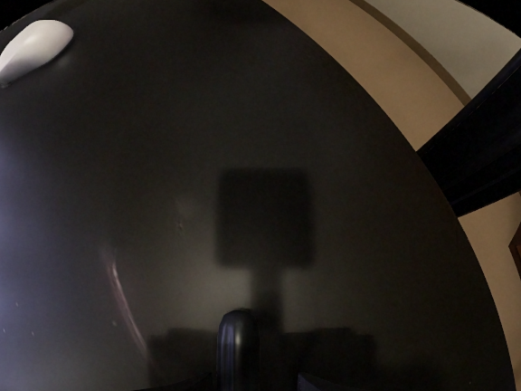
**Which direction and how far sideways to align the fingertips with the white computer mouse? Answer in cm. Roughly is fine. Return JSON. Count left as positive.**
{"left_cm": 19}

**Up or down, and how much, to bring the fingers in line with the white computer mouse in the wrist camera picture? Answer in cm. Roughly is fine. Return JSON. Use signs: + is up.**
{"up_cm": 23}

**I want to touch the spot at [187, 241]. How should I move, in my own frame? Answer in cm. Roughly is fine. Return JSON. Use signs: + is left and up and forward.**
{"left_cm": 3, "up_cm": 6, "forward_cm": 1}

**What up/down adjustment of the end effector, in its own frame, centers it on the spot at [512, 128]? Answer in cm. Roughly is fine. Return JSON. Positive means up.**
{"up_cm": 15}

